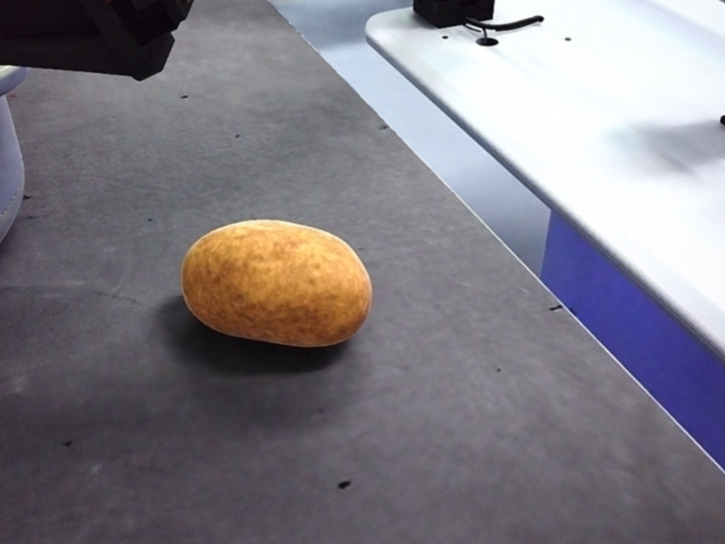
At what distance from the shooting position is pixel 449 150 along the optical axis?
211.7cm

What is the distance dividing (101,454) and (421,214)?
0.238m

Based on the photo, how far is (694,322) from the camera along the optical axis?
42.8 centimetres

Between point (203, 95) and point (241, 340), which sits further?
point (203, 95)

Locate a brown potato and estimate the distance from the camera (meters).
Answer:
(257, 299), 0.374 meters

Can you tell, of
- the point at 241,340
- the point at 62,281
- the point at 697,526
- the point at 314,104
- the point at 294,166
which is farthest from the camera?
the point at 314,104

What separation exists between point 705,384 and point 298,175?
0.362 meters

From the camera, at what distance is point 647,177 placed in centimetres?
53.3

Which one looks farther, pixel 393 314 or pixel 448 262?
pixel 448 262

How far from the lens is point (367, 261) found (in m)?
0.465

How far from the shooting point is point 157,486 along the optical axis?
0.340m

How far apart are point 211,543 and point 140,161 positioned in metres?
0.309

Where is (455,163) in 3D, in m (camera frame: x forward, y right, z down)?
(2.062, 0.228, -0.267)

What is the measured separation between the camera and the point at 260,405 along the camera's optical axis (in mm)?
377

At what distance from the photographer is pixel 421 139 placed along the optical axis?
216.0 centimetres

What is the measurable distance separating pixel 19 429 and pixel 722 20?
66.3 centimetres

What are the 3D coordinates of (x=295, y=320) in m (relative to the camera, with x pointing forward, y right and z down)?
(0.376, -0.030, 0.022)

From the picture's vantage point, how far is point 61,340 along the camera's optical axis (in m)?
0.411
